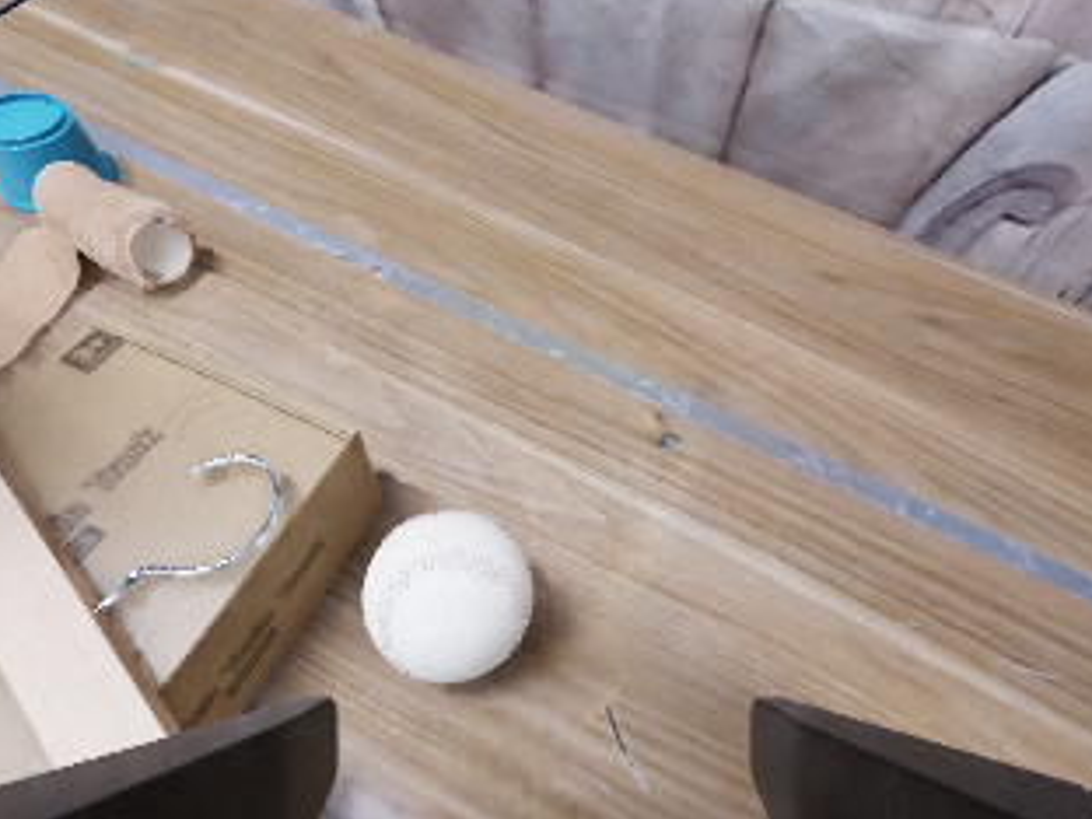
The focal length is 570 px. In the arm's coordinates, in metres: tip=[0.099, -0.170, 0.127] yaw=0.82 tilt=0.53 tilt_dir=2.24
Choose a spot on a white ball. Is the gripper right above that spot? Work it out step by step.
White ball: at (418, 586)
Going straight down, the gripper lands at: (506, 782)
Error right in the image ≈ -0.037 m
Error up in the image ≈ 0.064 m
Image right, in the arm's axes = (cos(yaw), sin(yaw)) = (cos(0.82), sin(0.82)) = (0.682, 0.731)
Image up, in the arm's axes = (-sin(yaw), cos(yaw)) = (-0.731, 0.682)
Move = error right × image right + error up × image up = -0.037 × (0.682, 0.731) + 0.064 × (-0.731, 0.682) = (-0.072, 0.017) m
New position = tip + move = (0.099, -0.170) + (-0.072, 0.017) = (0.027, -0.153) m
Distance to move = √((-0.072)² + 0.017²) = 0.074 m
Lined up (within 0.02 m)? 0.074 ≥ 0.02, so no
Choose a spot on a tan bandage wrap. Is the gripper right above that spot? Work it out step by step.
Tan bandage wrap: at (89, 211)
Going straight down, the gripper lands at: (506, 782)
Error right in the image ≈ -0.256 m
Error up in the image ≈ 0.295 m
Image right, in the arm's axes = (cos(yaw), sin(yaw)) = (cos(0.82), sin(0.82)) = (0.682, 0.731)
Image up, in the arm's axes = (-sin(yaw), cos(yaw)) = (-0.731, 0.682)
Move = error right × image right + error up × image up = -0.256 × (0.682, 0.731) + 0.295 × (-0.731, 0.682) = (-0.390, 0.014) m
New position = tip + move = (0.099, -0.170) + (-0.390, 0.014) = (-0.291, -0.156) m
Distance to move = √((-0.390)² + 0.014²) = 0.390 m
Lined up (within 0.02 m)? 0.390 ≥ 0.02, so no
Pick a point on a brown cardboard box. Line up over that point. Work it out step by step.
Brown cardboard box: at (141, 425)
Going straight down, the gripper lands at: (506, 782)
Error right in the image ≈ -0.160 m
Error up in the image ≈ 0.132 m
Image right, in the arm's axes = (cos(yaw), sin(yaw)) = (cos(0.82), sin(0.82)) = (0.682, 0.731)
Image up, in the arm's axes = (-sin(yaw), cos(yaw)) = (-0.731, 0.682)
Move = error right × image right + error up × image up = -0.160 × (0.682, 0.731) + 0.132 × (-0.731, 0.682) = (-0.206, -0.027) m
New position = tip + move = (0.099, -0.170) + (-0.206, -0.027) = (-0.107, -0.197) m
Distance to move = √((-0.206)² + (-0.027)²) = 0.208 m
Lined up before moving (within 0.02 m)? 0.208 ≥ 0.02, so no
